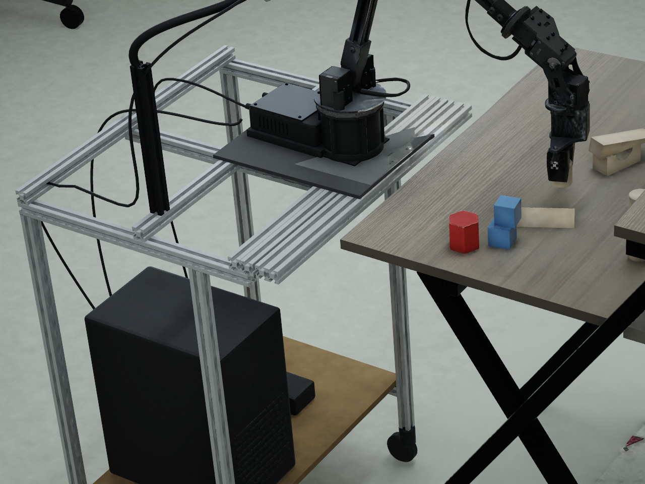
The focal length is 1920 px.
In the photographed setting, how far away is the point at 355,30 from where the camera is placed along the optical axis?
2606mm

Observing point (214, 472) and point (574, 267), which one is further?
point (214, 472)

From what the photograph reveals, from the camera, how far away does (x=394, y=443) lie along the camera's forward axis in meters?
3.239

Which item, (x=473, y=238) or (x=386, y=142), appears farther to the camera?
(x=386, y=142)

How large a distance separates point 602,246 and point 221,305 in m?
0.647

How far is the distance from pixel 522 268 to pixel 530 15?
1.064ft

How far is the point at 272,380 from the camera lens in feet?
9.414

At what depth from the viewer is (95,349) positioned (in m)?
2.873

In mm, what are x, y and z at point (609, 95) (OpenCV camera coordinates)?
(419, -214, 2799)

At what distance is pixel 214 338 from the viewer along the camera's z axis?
103.53 inches

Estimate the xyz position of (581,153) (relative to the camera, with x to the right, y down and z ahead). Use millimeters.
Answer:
(359, -123, 2663)

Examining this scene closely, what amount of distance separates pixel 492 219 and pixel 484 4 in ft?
0.932

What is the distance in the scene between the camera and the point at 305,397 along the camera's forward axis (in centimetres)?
310.9

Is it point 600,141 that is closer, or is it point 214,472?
point 600,141

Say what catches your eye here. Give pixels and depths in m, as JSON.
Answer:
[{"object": "long wooden block", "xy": [637, 137], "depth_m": 2.614}, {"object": "blue cube", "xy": [510, 214], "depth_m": 2.449}]

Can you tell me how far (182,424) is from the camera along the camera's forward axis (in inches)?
111.94

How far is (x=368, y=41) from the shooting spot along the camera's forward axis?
262.6cm

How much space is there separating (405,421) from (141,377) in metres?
0.548
